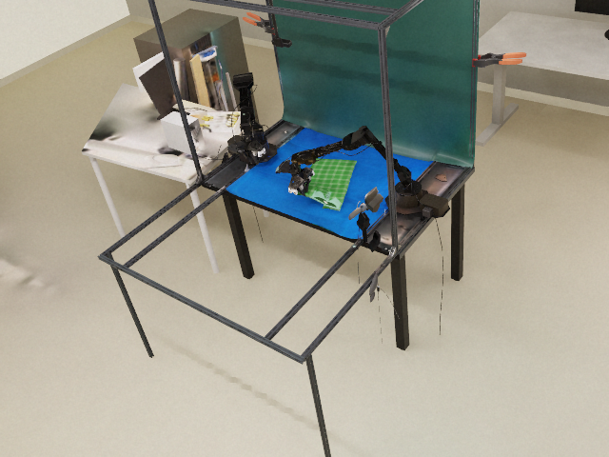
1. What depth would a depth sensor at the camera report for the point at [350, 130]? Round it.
3.6 meters
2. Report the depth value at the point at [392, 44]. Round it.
3.1 meters
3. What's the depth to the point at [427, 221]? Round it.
3.0 meters
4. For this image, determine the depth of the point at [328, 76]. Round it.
3.5 meters
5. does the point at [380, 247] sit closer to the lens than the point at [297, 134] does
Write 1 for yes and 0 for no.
1
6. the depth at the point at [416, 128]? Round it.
3.3 meters
